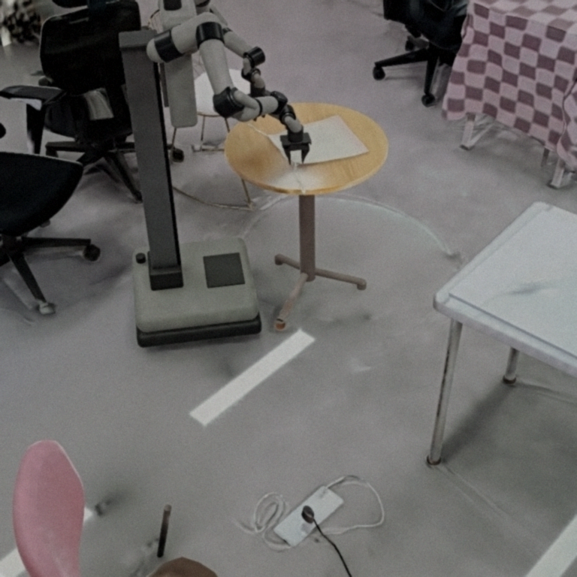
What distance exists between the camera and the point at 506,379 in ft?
12.335

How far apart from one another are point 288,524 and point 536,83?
2397 mm

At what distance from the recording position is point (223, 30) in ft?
11.962

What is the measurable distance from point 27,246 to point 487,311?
2.222 meters

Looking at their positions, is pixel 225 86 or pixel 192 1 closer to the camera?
pixel 225 86

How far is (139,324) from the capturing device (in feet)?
12.574

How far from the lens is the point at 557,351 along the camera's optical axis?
9.093ft

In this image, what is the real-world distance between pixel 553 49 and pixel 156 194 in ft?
6.313

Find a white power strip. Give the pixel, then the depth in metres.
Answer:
(323, 505), 3.341 metres

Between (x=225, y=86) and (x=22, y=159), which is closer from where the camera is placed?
(x=225, y=86)

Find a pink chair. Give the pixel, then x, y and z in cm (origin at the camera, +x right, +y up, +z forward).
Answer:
(56, 530), at (-58.5, -61.0, 252.9)

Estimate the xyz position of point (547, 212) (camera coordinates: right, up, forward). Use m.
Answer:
(0.841, 0.248, 3.254)

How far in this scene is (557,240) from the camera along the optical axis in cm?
313.8

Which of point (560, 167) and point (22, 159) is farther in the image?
point (560, 167)

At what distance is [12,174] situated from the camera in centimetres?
411.7

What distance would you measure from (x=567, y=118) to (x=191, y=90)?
6.149ft

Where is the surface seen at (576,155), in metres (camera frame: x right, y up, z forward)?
(1.297, 0.600, 4.508)

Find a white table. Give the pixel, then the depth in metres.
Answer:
(515, 336), 2.825 metres

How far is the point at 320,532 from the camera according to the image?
3234 millimetres

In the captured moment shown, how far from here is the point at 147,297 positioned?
153.54 inches
